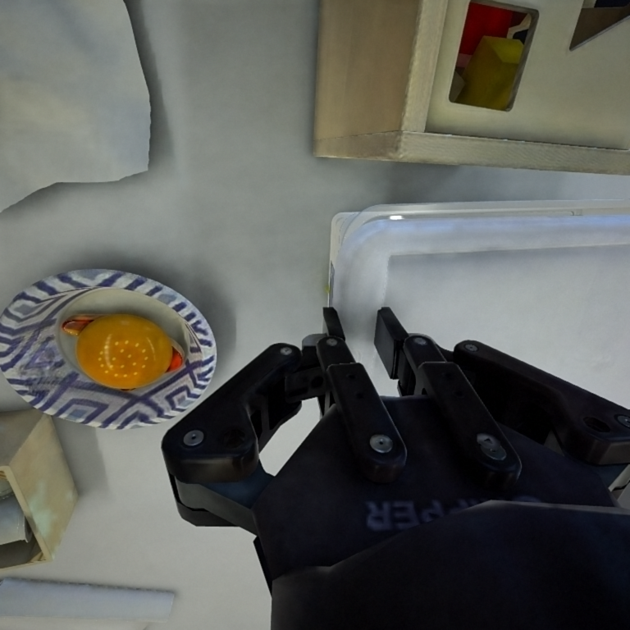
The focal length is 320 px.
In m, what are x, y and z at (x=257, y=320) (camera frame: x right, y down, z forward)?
(-0.055, 0.005, 0.307)

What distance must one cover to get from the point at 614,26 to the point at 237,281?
0.267m

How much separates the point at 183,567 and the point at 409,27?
24.44 inches

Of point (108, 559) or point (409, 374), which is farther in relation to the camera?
point (108, 559)

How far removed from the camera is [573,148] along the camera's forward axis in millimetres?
148

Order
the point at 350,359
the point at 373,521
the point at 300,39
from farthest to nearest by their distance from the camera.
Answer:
the point at 300,39 > the point at 350,359 > the point at 373,521

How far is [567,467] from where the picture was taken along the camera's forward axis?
0.077 metres

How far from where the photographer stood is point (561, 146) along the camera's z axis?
146 millimetres

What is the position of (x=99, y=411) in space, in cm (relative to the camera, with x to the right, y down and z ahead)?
(-18.9, 8.4, 27.7)

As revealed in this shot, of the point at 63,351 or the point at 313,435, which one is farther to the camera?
the point at 63,351

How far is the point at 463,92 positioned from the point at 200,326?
259mm

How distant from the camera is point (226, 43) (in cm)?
20.9

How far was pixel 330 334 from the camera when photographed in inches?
5.44

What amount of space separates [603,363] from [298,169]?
0.288 m

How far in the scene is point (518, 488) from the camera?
0.071 m

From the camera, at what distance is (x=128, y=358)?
0.256 m

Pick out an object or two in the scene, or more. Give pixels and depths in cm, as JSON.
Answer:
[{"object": "orange toy", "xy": [141, 362], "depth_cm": 26.1}]

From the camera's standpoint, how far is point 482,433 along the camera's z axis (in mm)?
77
